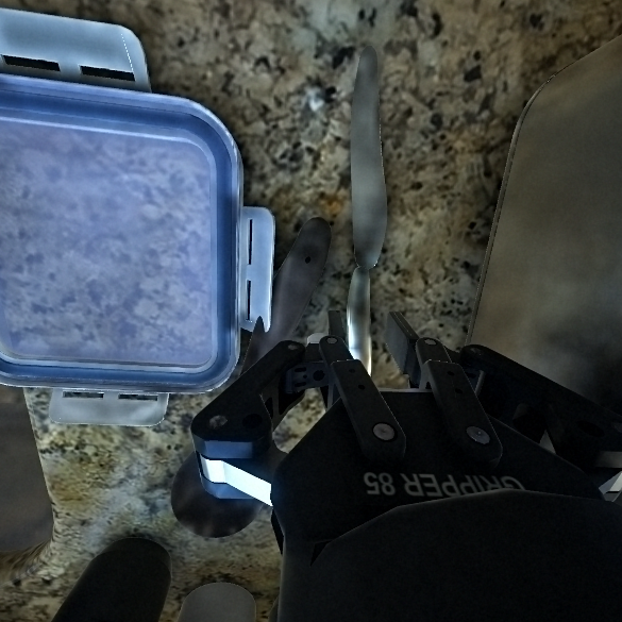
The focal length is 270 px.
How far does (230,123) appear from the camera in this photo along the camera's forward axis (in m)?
0.15

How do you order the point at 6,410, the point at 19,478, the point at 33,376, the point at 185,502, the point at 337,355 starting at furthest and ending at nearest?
the point at 6,410 > the point at 19,478 > the point at 185,502 > the point at 33,376 > the point at 337,355

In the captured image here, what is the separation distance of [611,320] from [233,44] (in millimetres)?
213

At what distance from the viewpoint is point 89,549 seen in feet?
0.79

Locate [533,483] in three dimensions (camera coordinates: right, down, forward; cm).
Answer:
(5.5, 4.2, 6.7)

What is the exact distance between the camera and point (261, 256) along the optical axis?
0.16m

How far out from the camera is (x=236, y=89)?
0.15 m

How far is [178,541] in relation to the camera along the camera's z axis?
0.796 ft

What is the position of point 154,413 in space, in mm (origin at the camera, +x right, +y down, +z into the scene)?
(-109, 70, 188)

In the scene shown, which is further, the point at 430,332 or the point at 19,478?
the point at 19,478

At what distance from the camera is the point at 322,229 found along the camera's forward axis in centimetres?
16.1

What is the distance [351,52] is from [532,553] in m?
0.20

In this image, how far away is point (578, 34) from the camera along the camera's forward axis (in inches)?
5.79

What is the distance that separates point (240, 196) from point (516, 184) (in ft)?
0.49

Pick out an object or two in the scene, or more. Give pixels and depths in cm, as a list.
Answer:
- dinner knife (366,196): 16.2 cm
- dark serving spoon (315,234): 16.0 cm
- clear lid (125,262): 16.6 cm

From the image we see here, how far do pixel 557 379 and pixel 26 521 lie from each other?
1.751ft

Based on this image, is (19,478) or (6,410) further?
(6,410)

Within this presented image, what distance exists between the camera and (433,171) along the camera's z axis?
164 mm
